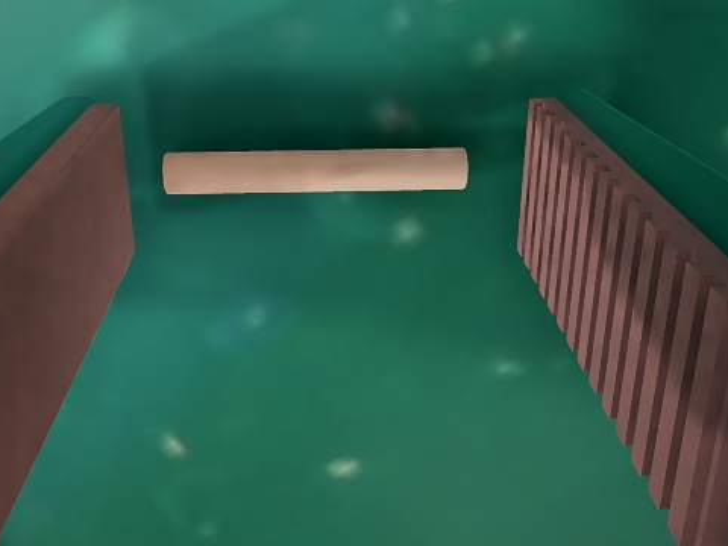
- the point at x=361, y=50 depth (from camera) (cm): 11.0
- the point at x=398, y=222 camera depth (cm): 11.9
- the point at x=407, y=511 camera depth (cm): 14.0
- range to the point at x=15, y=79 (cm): 10.9
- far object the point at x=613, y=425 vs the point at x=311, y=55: point at x=613, y=425
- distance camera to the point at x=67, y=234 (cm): 8.2
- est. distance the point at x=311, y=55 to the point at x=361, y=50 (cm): 0.6
